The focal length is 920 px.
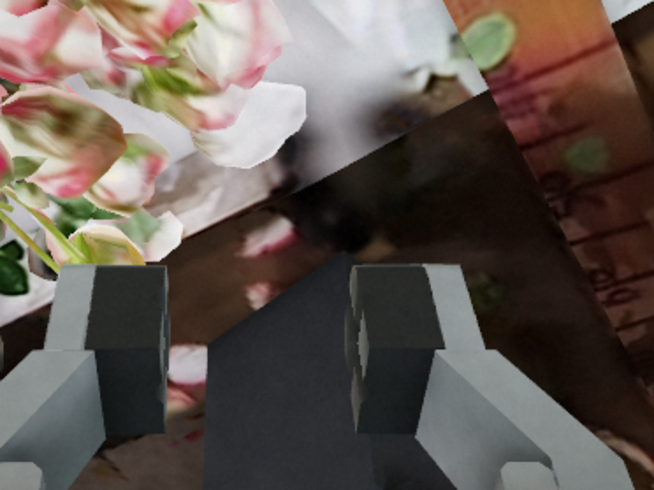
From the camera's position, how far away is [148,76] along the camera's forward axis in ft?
1.48

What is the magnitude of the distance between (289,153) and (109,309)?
47.3cm

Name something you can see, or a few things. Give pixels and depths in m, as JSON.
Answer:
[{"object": "wooden measuring board", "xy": [544, 79], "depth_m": 0.552}]

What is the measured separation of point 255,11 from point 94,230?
0.470 feet

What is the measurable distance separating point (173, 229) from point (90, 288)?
505 millimetres

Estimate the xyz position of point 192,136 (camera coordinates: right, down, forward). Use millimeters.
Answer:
(-84, -68, 565)

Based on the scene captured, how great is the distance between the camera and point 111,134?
1.483 feet

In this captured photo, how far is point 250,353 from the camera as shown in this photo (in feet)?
2.18

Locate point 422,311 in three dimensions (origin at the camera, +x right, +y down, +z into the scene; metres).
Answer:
(0.012, 0.008, 0.122)

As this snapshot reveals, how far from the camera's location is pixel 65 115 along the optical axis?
44.2cm

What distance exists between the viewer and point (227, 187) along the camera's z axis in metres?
0.60

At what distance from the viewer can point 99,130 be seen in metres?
0.45

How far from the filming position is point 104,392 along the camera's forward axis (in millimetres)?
118

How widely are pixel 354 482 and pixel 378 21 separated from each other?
0.26m

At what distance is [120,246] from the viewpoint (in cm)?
46.5
